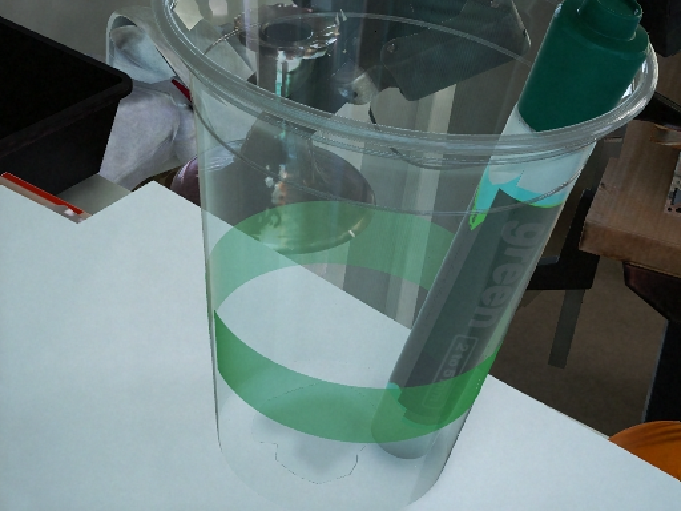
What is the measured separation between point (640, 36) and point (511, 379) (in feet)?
6.537

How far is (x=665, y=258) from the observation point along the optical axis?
42.26 inches

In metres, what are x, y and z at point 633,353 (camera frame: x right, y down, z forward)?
(0.548, 0.183, 2.300)

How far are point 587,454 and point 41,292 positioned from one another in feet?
0.474

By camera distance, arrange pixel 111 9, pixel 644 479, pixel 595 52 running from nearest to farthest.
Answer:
pixel 595 52
pixel 644 479
pixel 111 9

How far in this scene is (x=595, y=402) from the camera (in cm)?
216.0

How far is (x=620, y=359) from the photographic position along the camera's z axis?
89.64 inches

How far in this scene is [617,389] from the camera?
2201 millimetres

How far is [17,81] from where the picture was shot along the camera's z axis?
1.983 ft

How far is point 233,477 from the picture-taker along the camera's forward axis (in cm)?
27.6

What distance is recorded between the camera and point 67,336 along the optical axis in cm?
30.6

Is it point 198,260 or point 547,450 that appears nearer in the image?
point 547,450

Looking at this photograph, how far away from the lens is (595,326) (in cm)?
235.4

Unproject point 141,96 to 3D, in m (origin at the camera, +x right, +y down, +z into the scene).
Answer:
(-0.139, -0.111, 0.860)

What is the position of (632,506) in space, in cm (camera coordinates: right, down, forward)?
(6.7, 5.7, 28.1)

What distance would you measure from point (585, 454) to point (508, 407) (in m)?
0.023

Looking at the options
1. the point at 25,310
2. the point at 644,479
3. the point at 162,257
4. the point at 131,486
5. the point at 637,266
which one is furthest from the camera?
the point at 637,266

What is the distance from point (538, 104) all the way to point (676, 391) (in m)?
1.637

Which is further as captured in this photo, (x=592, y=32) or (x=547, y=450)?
(x=547, y=450)

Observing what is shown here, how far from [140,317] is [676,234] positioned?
834 mm

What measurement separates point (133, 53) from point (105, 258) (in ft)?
1.866

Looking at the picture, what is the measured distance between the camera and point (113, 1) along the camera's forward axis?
0.980 m

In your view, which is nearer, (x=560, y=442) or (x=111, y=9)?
(x=560, y=442)
